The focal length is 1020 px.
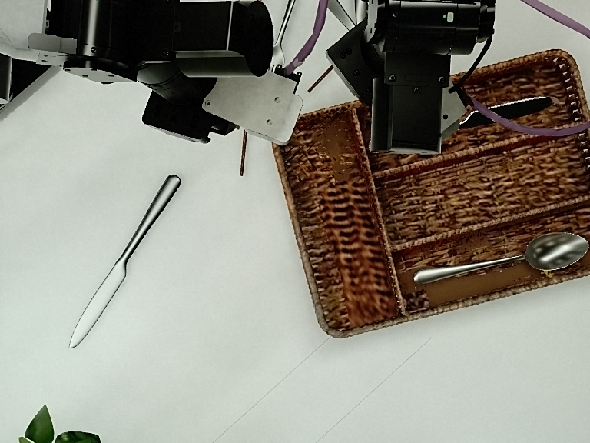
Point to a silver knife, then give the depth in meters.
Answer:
(169, 188), 1.101 meters

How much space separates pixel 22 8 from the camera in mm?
689

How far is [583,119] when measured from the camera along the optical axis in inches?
42.71

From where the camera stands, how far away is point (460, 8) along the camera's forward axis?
0.72 m

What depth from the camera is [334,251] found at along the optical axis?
1109 millimetres

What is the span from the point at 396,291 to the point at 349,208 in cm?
10.8

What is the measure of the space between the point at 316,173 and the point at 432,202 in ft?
0.43

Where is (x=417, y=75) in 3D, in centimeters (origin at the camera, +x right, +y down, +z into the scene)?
(9.4, -11.1, 78.1)

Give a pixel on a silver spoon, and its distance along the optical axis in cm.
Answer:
[550, 253], 111.9 cm

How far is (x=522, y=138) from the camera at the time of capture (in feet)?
3.55

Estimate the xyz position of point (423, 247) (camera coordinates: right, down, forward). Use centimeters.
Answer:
(14.1, 2.8, 111.4)

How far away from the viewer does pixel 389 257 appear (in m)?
1.07

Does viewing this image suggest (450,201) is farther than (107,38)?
Yes

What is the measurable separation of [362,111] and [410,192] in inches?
4.05

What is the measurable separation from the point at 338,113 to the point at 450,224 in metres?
0.17

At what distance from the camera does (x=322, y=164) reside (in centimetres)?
111.1

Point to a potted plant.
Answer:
[35, 430]

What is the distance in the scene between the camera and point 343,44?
89.9cm

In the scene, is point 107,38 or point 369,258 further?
point 369,258
